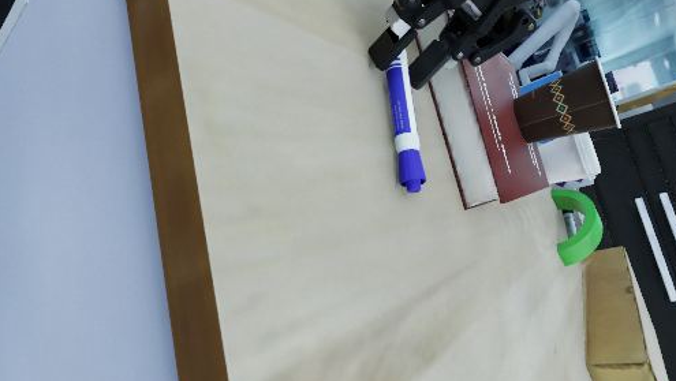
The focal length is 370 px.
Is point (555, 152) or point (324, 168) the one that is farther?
point (555, 152)

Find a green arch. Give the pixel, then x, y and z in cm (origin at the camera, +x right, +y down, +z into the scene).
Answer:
(592, 228), at (42.0, 6.4, 55.1)

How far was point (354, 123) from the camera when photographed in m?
0.237

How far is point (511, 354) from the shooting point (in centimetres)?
32.2

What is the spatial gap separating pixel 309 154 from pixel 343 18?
0.398 ft

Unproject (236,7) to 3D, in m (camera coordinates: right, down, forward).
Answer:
(-0.047, -0.090, 0.190)

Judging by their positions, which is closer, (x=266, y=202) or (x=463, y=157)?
(x=266, y=202)

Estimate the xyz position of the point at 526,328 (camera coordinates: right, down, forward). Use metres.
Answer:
(0.198, 0.144, 0.367)

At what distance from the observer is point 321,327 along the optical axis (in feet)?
0.579

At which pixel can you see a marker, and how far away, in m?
(400, 133), 0.256 m

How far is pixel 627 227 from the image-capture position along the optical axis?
83.7cm

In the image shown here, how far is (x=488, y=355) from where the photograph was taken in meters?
0.288

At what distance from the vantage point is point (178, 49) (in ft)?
0.529

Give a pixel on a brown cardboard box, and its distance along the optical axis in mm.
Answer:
[639,378], 469 mm

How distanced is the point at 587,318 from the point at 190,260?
26.11 inches

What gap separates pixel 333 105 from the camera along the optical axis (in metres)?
0.226

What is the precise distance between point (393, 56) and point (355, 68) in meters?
0.029

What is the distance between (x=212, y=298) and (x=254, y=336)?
2.2cm

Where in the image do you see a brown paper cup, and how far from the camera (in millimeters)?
(549, 104), 395 millimeters

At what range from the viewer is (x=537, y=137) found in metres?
0.423

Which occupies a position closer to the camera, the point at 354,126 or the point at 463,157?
the point at 354,126
